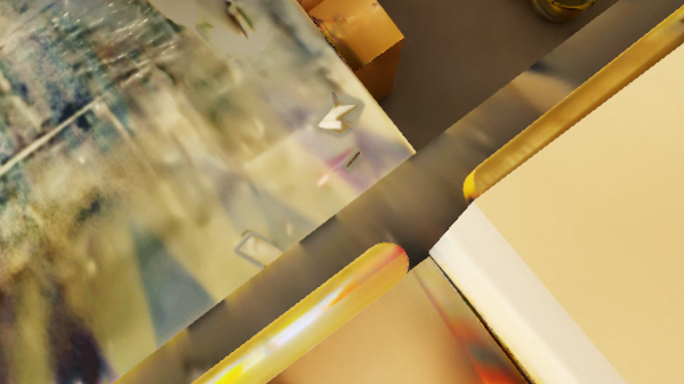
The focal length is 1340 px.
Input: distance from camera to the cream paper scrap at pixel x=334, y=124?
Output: Its depth is about 10.7 feet.
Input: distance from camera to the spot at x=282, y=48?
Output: Its depth is about 10.8 feet.
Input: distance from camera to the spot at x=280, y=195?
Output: Its depth is about 10.6 feet.
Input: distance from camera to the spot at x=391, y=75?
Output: Its depth is about 12.3 feet.
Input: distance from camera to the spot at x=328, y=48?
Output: Its depth is about 10.8 feet.
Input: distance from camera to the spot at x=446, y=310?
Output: Its depth is about 9.2 feet.
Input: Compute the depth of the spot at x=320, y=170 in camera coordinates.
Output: About 10.6 feet.
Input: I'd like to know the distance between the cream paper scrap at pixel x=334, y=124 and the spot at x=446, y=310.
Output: About 2.1 feet apart.
